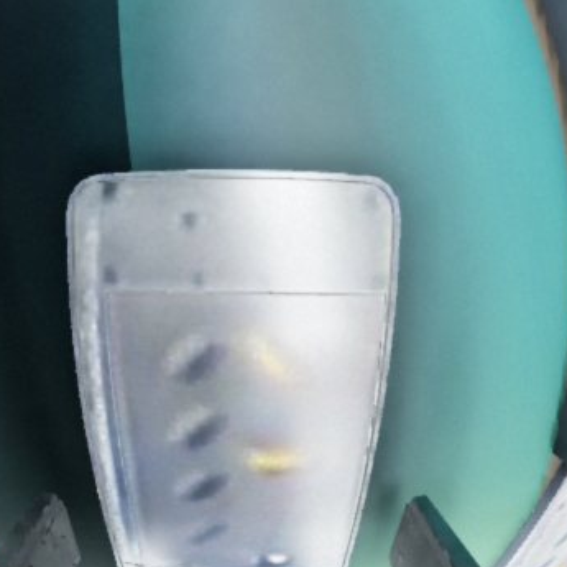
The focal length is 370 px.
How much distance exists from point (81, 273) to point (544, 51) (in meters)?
0.148

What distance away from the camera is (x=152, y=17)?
7.4 centimetres

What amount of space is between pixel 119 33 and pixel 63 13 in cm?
2.1

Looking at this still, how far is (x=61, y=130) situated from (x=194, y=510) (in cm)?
10.6

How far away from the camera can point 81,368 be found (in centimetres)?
7.8

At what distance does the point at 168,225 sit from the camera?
0.250ft

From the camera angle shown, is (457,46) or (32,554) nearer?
(32,554)

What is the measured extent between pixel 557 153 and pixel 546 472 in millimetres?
111

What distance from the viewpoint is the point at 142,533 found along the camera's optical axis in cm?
8.7

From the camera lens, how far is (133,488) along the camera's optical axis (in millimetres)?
84

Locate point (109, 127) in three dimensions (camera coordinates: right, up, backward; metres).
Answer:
(-0.041, 0.038, -0.077)

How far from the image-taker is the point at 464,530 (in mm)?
105

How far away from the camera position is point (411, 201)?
0.086m

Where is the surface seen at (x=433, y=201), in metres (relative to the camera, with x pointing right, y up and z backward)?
(0.037, 0.020, -0.087)

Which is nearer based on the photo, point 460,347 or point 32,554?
point 32,554

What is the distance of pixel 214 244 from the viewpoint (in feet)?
0.255

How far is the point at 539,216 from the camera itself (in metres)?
0.090

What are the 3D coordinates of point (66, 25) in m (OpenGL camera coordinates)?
(-0.056, 0.070, -0.071)

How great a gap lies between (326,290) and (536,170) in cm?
7.3
